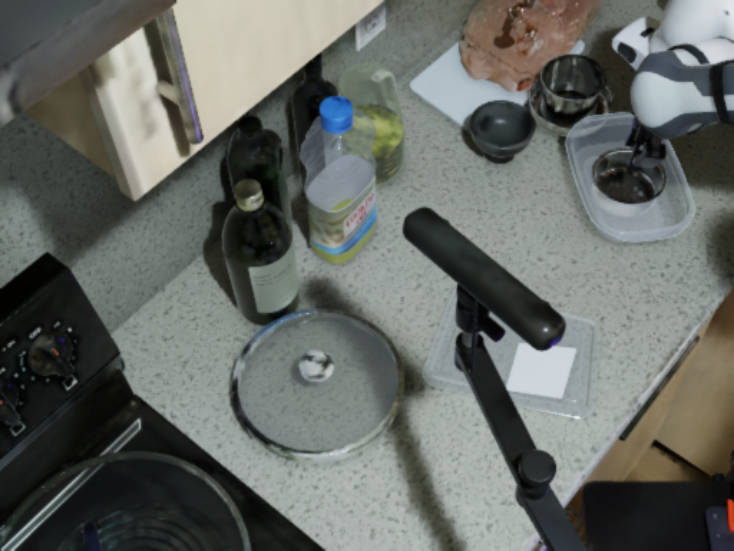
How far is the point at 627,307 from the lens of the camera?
1415 mm

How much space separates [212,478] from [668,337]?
64.3cm

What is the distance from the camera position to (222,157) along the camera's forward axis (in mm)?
1396

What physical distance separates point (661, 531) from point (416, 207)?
57.5 cm

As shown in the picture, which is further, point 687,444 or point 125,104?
point 687,444

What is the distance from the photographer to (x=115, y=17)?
50.8 cm

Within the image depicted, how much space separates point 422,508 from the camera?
125.4cm

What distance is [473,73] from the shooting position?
165.4cm

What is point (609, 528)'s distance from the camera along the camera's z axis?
4.333ft

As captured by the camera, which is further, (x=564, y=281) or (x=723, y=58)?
(x=564, y=281)

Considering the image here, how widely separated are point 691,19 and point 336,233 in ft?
1.744

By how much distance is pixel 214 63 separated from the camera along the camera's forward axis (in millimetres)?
766

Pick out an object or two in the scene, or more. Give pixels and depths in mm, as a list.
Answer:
- glass pot lid (300,398): 1298 mm
- dark olive oil bottle (254,218): 1248 mm
- stove knob (50,355): 1056 mm
- plastic cooking oil bottle (344,194): 1339 mm

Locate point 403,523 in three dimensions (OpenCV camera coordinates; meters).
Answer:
(0.045, 0.305, 1.244)

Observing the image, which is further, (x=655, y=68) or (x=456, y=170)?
(x=456, y=170)

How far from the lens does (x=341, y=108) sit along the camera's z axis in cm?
126.1

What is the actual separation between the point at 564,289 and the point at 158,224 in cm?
57.3

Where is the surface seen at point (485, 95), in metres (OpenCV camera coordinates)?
(0.192, -0.293, 1.643)
